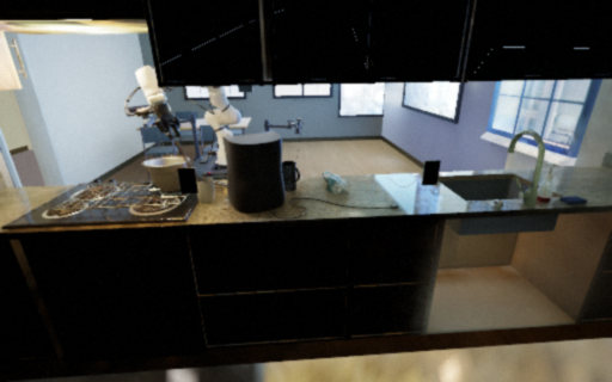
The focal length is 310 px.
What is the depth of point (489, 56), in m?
1.25
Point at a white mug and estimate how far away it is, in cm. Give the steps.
Location: (204, 193)
Opposite edges: (206, 176), (206, 204)
Size in pixels = 204 − 176 = 28 px
Real size ≈ 15.1 cm
Distance from the camera = focal length × real size / size in pixels = 310 × 15.1 / 28 = 167.2 cm
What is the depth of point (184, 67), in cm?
118.0
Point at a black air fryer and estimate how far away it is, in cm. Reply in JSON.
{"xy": [255, 186], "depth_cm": 143.8}
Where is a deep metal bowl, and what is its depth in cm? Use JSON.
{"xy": [173, 180], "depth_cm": 164.7}
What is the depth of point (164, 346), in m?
1.70
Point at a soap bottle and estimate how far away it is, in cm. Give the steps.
Location: (543, 192)
Opposite edges: (542, 201), (552, 163)
Size in pixels = √((552 − 542)² + (201 − 163)²) = 39 px
Real size ≈ 19.3 cm
Distance from the camera = focal length × real size / size in pixels = 310 × 19.3 / 39 = 153.4 cm
